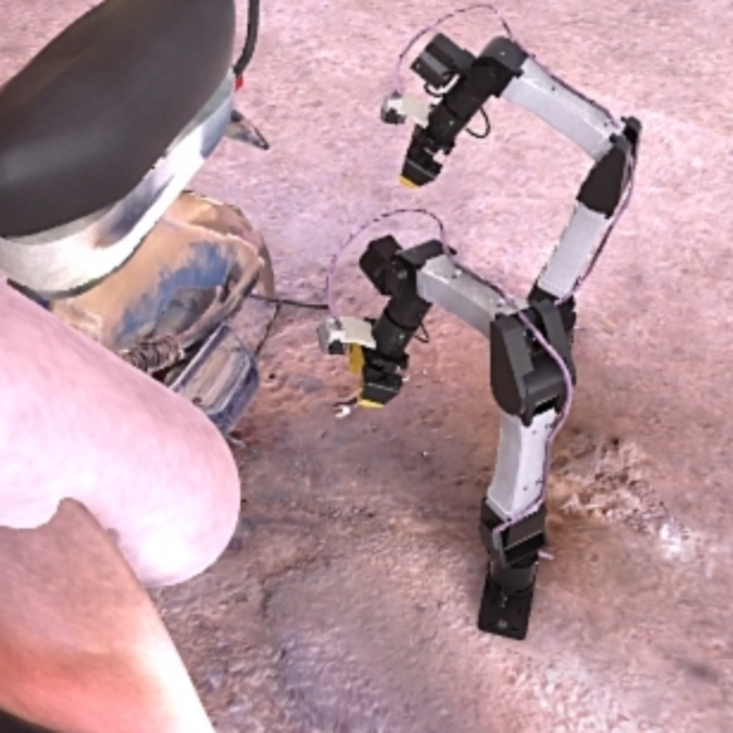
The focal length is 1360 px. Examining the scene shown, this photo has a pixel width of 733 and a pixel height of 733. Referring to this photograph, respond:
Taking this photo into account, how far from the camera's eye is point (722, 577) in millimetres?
2050

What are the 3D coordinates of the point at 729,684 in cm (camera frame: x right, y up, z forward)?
(49.3, -43.1, 191.0)

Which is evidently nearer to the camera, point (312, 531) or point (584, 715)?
point (584, 715)

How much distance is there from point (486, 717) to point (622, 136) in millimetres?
857

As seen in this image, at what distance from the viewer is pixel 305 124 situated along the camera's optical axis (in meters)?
2.841

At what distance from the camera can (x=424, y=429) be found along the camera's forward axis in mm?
2224

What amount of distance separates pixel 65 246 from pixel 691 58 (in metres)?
1.983

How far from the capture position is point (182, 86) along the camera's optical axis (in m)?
1.663

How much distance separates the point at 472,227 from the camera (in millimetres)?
2623

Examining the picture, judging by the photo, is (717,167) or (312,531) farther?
(717,167)

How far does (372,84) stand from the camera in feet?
9.749

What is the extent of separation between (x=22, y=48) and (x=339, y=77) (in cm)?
71.9

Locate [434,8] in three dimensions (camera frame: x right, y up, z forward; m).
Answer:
(0.163, 0.863, 3.239)

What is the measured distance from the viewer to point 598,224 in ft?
6.990

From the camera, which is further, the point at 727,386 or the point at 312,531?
the point at 727,386

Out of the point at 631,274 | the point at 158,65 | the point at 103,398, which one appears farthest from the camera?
the point at 631,274

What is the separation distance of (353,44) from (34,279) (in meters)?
1.649

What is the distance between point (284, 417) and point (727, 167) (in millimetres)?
1173

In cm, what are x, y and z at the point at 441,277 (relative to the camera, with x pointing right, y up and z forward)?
(10.0, 12.0, 181.9)

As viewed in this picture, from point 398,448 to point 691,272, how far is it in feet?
2.413

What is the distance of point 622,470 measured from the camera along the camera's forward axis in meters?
2.196

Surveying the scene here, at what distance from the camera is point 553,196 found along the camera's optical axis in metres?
2.713

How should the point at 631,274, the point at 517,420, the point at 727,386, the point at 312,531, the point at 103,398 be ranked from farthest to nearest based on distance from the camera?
the point at 631,274
the point at 727,386
the point at 312,531
the point at 517,420
the point at 103,398
